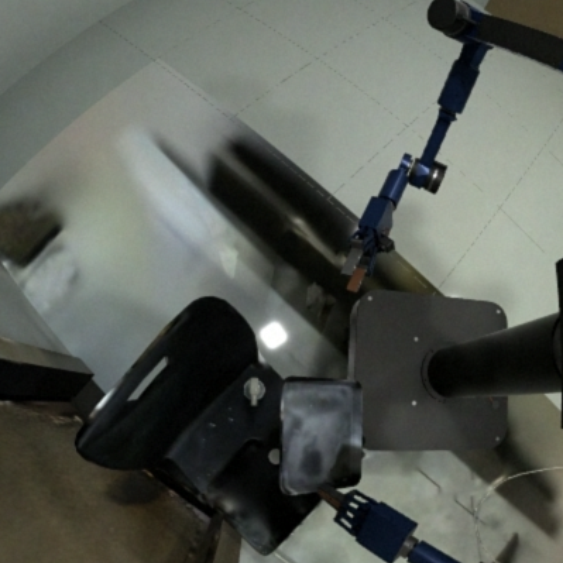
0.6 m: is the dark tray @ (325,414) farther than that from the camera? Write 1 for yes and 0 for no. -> 1
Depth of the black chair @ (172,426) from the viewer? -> around 0.96 m
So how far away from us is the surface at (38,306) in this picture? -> around 1.56 m
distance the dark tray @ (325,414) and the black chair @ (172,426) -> around 0.40 m
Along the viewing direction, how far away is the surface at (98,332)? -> around 1.54 m
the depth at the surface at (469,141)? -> around 1.89 m
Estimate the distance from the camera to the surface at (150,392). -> around 0.80 m
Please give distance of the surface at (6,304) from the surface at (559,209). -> around 2.53 m
